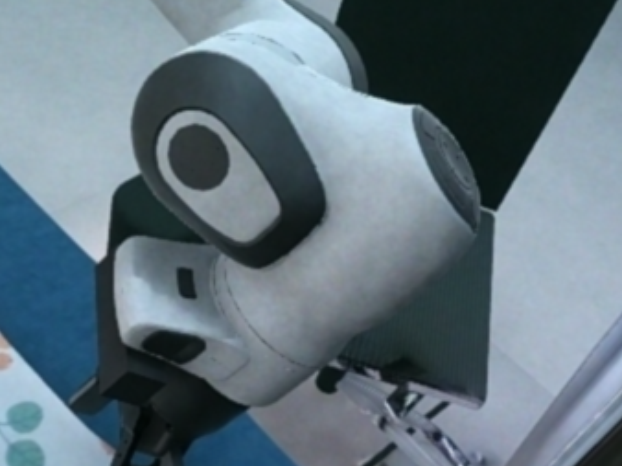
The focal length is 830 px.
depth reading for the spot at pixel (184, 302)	17.2 inches.
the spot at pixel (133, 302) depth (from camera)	16.7 inches.
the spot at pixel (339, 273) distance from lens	16.2 inches.
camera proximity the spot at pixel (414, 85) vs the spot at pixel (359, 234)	The spot at pixel (359, 234).
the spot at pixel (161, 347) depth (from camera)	17.0 inches.
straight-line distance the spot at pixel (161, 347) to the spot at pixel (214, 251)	2.8 inches.
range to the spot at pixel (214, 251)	18.8 inches.
